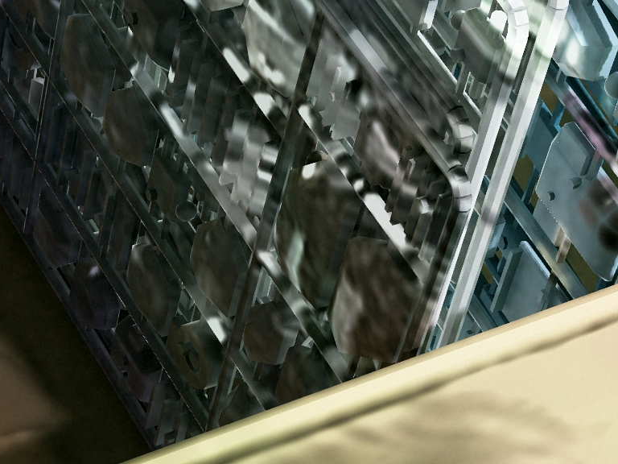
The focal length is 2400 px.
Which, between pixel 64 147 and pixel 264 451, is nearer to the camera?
pixel 264 451

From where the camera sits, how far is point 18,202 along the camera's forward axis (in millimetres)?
542

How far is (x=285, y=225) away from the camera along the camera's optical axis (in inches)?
16.83

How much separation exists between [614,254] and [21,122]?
169mm

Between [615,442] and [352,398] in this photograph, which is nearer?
[352,398]

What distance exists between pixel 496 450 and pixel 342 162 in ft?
0.19

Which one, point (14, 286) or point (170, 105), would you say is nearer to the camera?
point (170, 105)

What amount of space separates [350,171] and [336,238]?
0.59 inches

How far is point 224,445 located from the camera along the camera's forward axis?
14.99 inches

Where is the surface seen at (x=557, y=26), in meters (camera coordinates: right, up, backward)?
(0.041, 0.034, -0.395)

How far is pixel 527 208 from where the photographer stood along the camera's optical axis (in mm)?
450

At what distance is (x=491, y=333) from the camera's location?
394 millimetres

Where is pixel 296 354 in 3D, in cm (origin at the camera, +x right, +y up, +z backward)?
(-0.2, -2.2, -44.1)

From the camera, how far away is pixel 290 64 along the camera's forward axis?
0.41m

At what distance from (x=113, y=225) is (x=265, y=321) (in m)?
0.07

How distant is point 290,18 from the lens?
0.41 metres

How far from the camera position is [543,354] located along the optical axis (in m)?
0.40
